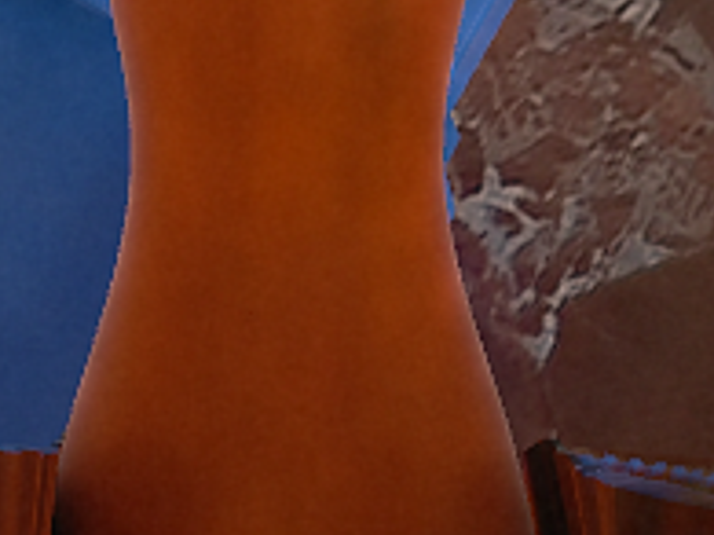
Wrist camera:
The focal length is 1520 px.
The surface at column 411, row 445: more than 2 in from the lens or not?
yes
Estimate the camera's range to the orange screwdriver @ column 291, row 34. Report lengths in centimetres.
7.8 cm
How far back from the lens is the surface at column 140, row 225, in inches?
3.3 in
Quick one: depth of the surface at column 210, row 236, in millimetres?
81 mm
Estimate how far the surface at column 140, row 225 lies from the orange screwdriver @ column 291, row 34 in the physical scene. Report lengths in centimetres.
1.5 cm
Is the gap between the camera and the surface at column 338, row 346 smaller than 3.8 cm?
no
